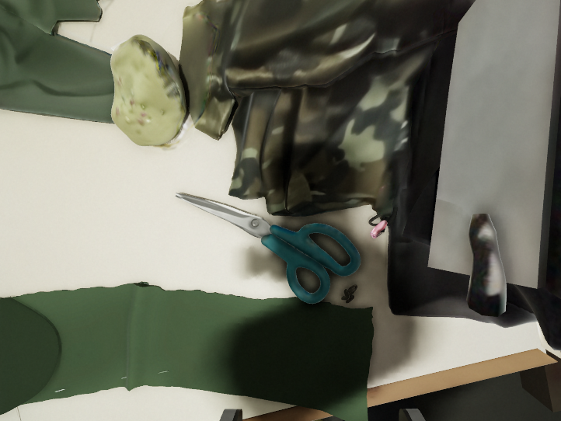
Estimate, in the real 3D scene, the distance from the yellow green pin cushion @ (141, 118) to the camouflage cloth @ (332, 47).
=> 0.193 m
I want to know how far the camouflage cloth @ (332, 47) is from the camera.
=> 0.234 m
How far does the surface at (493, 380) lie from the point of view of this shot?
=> 0.956 m
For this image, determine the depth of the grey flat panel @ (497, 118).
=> 0.138 m
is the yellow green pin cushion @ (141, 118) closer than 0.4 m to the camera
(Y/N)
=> Y
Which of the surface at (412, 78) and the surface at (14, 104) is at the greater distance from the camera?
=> The surface at (14, 104)
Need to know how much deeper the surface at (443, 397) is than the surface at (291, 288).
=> 0.705 m
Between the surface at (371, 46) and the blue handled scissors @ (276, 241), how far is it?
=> 0.206 m
